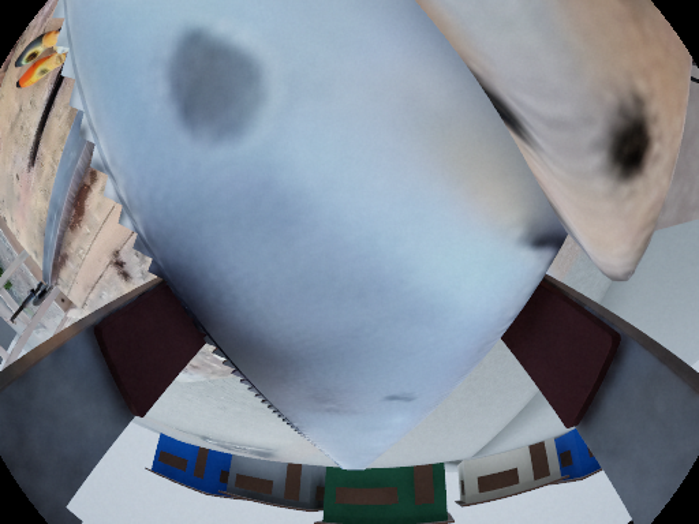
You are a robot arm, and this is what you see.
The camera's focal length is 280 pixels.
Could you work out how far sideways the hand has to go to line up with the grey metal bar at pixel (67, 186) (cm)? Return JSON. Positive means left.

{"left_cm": 37.9}

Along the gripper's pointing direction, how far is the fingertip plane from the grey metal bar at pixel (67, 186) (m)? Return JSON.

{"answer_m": 0.148}

